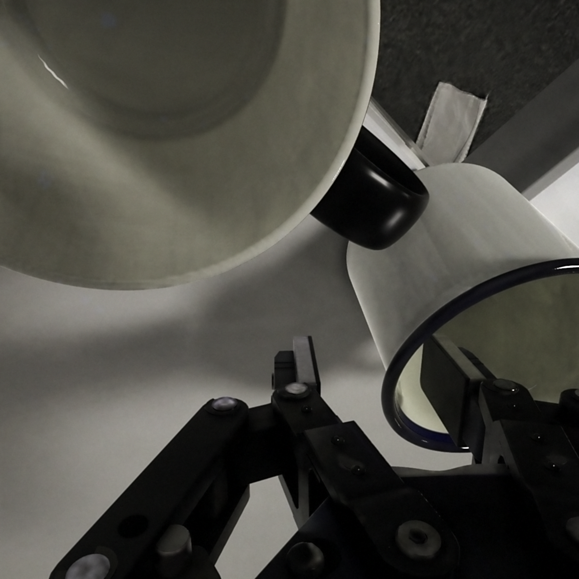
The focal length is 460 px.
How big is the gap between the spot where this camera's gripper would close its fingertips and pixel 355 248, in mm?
50

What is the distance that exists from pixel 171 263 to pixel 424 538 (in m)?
0.071

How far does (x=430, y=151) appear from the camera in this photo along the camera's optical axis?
1160 millimetres

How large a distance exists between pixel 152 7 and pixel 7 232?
0.081 meters

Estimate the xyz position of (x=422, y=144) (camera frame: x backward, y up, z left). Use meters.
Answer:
(-1.151, 0.360, -0.331)

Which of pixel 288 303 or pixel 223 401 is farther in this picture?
pixel 288 303

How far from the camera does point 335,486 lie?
7.9 centimetres

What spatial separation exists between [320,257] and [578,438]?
12.5 centimetres

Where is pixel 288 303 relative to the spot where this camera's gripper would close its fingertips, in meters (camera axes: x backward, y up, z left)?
(-0.060, 0.018, 0.028)

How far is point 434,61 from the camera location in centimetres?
103.0

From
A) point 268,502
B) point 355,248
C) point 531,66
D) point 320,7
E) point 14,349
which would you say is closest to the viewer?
point 320,7

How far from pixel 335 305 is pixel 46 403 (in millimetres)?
165

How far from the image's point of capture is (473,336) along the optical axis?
21.5cm

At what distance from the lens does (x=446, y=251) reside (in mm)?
149

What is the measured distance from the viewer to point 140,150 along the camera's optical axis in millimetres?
143

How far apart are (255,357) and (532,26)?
112.2 centimetres

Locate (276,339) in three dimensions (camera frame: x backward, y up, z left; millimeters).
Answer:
(-242, -26, 7)

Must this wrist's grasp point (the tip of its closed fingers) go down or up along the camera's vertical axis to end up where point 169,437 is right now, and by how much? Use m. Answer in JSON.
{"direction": "down", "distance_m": 0.066}

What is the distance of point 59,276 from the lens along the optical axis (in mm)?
94

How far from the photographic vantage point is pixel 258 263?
0.210 meters

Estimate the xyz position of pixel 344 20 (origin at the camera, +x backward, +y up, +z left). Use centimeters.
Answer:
(-8.3, 4.8, -1.0)

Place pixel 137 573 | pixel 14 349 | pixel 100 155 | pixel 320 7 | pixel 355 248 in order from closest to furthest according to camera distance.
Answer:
pixel 137 573, pixel 320 7, pixel 100 155, pixel 355 248, pixel 14 349

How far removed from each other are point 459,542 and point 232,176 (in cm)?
9.5

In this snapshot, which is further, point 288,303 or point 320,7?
point 288,303

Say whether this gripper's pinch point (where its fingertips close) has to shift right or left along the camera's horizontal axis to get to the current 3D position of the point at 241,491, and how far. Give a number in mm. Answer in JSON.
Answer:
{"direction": "left", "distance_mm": 39}

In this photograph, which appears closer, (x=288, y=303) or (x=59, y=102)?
(x=59, y=102)

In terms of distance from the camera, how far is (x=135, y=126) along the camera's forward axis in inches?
5.91
